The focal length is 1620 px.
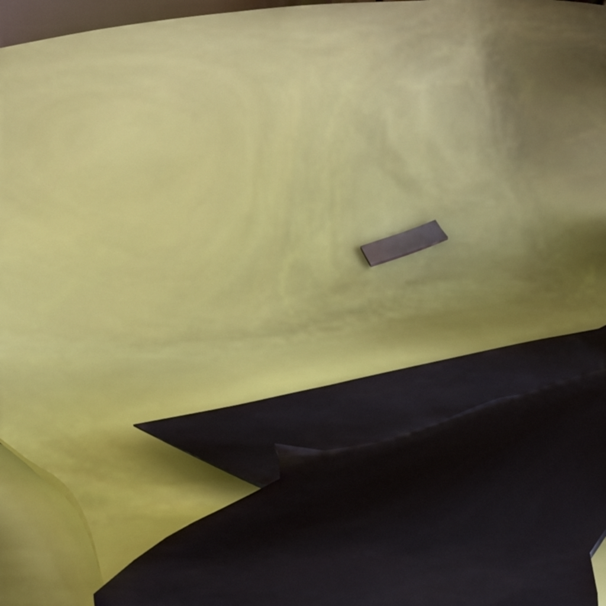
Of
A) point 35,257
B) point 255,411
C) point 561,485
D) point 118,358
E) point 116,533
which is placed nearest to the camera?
point 561,485

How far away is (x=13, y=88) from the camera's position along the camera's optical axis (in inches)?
45.94

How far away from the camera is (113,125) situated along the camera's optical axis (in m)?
1.15

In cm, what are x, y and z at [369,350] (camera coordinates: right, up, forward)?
(4.2, -3.0, 101.2)

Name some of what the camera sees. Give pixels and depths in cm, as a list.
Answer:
- grey snippet (429, 231): 114.4 cm

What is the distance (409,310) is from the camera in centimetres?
107.9

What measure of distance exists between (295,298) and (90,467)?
10.03 inches

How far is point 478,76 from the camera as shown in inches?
48.45

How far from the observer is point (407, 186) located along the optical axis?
116.4 centimetres

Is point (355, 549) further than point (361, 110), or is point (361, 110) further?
point (361, 110)

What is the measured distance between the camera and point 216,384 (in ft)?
3.18

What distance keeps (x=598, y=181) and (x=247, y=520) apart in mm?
628

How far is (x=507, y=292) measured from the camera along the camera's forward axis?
111.0 centimetres

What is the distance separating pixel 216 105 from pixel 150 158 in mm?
64

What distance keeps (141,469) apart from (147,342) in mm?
189

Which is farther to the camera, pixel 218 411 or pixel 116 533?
pixel 218 411

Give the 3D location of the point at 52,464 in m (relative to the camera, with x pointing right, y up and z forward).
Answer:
(-0.130, -0.084, 0.843)

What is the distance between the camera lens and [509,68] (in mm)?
1235
